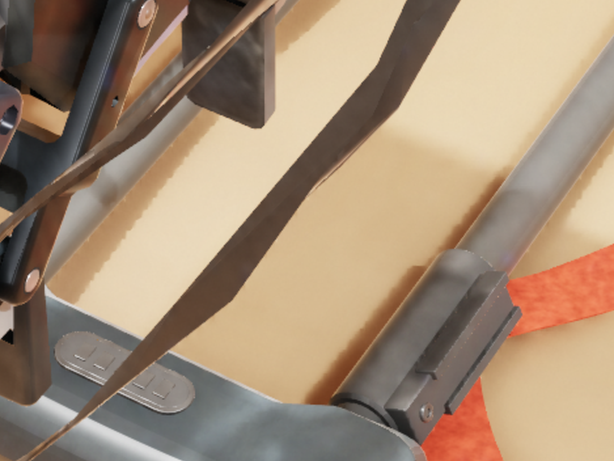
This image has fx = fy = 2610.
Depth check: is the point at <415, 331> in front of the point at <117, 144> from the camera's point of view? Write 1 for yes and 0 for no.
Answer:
0
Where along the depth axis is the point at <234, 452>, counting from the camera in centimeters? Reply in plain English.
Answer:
Approximately 60.1 centimetres.
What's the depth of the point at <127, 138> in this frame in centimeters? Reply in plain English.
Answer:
The point at <127, 138> sits about 31.4 centimetres away.
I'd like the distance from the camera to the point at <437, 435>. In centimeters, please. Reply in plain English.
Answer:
The camera is 63.6 centimetres from the point at <437, 435>.
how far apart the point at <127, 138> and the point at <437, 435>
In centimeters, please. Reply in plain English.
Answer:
Somewhere around 33.2 centimetres.
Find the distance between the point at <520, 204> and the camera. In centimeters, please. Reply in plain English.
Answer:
Its depth is about 67.2 centimetres.
